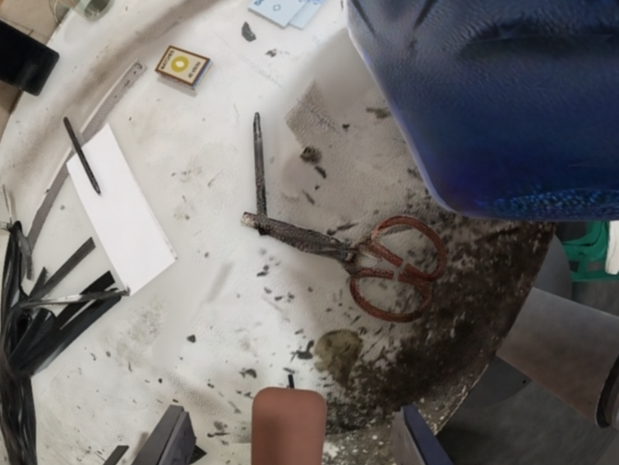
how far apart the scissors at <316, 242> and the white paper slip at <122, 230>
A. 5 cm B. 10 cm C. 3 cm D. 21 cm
D

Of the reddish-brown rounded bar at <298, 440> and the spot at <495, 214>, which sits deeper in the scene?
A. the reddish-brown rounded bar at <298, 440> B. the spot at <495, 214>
B

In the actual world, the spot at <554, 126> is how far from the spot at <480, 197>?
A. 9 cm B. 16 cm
A

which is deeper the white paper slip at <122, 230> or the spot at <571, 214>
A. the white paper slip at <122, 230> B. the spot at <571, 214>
A

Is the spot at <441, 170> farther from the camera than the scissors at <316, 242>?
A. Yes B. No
B

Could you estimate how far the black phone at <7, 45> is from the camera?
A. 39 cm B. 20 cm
B

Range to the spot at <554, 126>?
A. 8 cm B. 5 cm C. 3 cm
A

